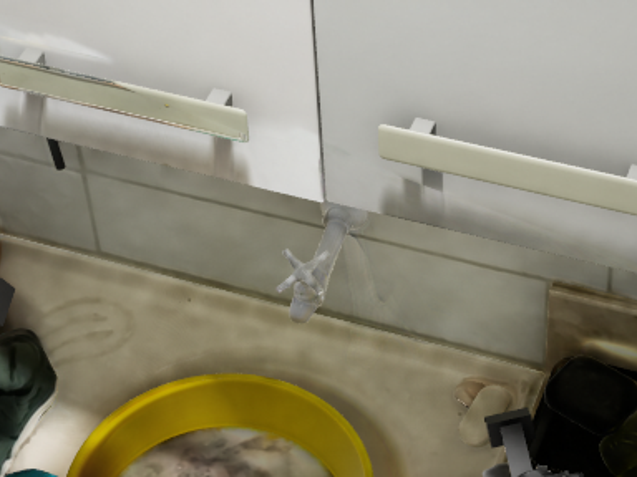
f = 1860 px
- Can you tell me whether the point at [481, 22] or the tap at [340, 221] is closer to the camera?
- the point at [481, 22]
- How much distance separates the camera from the black rounded block at [579, 378]? Give it in meters. Roughly is fine.
- 1.9m
- What's the straight distance from the point at [583, 192] over to the tap at [340, 221]? Give it in meters. Roughly is fine.
- 0.6m
- What's the distance from my viewpoint to the point at [239, 2]? Give it in meters. Roughly is fine.
- 1.4m
- Distance from camera: which is greater, the point at [151, 441] or the point at [213, 166]?
- the point at [151, 441]
- Can you tell how far the point at [609, 7] is from the camera? Give it in meters. Roughly is fine.
- 1.2m
- Is the separation between the point at [413, 86] and the camera under 0.9m?
- no
- i need the depth for the point at [583, 192]
Give it in meters. Roughly is fine.
- 1.3m
